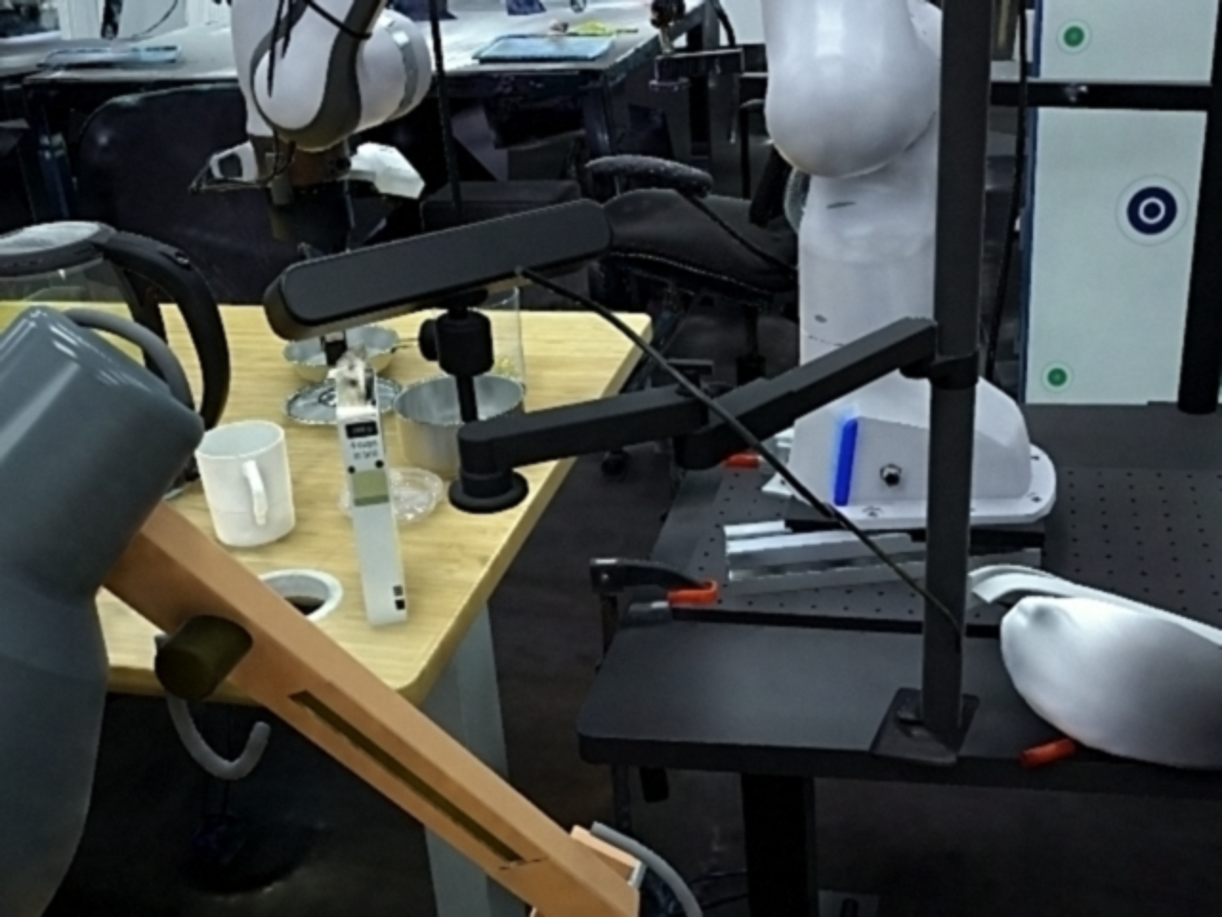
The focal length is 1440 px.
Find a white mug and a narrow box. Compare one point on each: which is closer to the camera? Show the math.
White mug: pixel (252, 516), depth ≈ 116.5 cm
Narrow box: pixel (379, 549), depth ≈ 102.6 cm
Compare the depths: 102.6 < 116.5
Closer to the camera: narrow box
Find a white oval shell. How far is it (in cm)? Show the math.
Location: (1125, 658)
Edge pixels: (1073, 738), (1119, 596)
Apparent size = √((1119 - 1073)² + (738 - 596)²) = 149 px
Physical size ≈ 10.3 cm
Depth = focal length · physical size / apparent size = 1440 · 10.3 / 149 = 99.5 cm
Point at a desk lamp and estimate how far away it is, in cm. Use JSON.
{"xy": [115, 463], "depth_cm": 35.0}
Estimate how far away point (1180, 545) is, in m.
1.180
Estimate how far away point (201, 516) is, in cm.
123.6
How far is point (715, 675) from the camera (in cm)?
109.6
